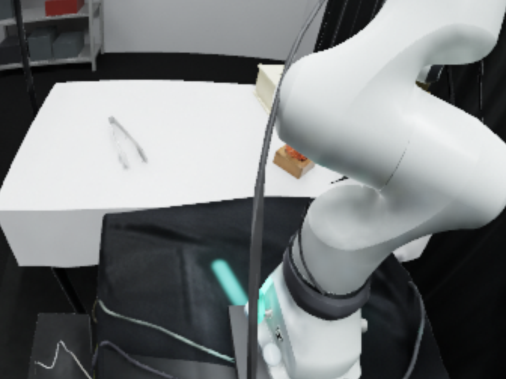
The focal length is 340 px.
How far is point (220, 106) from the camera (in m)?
1.03
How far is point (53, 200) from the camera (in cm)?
68.5
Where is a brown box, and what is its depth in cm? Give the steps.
Position in the image: (297, 172)
Edge pixels: (275, 150), (308, 172)
Span in the image = √((308 - 275)² + (172 - 150)²) = 40 px
Actual span ≈ 10.1 cm
Distance = focal length × actual span / span in the image = 340 × 10.1 / 40 = 85.8 cm
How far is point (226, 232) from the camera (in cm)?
63.4
